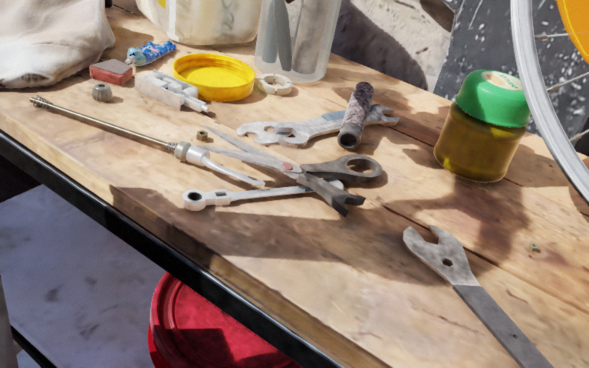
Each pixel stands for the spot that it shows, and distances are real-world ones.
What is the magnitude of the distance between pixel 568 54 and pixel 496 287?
386mm

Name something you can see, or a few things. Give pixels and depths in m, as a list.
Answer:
- yellow jar lid [226,80]: 0.594 m
- dark handled cone wrench [495,321]: 0.351 m
- scissors [311,177]: 0.428 m
- small jar [459,148]: 0.498 m
- silver bicycle wheel [549,119]: 0.433 m
- flat wrench [246,128]: 0.511 m

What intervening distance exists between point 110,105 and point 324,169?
0.735 feet

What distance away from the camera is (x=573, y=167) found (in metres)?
0.43

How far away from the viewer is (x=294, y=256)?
37.5 centimetres

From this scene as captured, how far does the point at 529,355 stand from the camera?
1.088 ft

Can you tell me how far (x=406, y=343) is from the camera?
0.33 m

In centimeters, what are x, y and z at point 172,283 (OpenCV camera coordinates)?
(-14.3, 11.7, 61.0)

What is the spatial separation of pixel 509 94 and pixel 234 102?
0.27 meters

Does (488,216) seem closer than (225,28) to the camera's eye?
Yes

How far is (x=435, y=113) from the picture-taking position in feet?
2.07

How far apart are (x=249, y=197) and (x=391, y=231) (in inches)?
4.64

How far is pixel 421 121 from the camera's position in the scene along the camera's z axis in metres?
0.60

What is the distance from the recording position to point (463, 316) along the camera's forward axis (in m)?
0.36

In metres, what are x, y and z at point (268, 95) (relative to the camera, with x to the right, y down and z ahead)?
(-0.030, -0.100, 0.588)

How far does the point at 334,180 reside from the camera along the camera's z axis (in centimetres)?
45.1

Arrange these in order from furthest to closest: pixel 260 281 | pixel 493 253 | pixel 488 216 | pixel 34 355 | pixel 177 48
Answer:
pixel 34 355 > pixel 177 48 > pixel 488 216 > pixel 493 253 > pixel 260 281

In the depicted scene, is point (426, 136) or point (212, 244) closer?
point (212, 244)
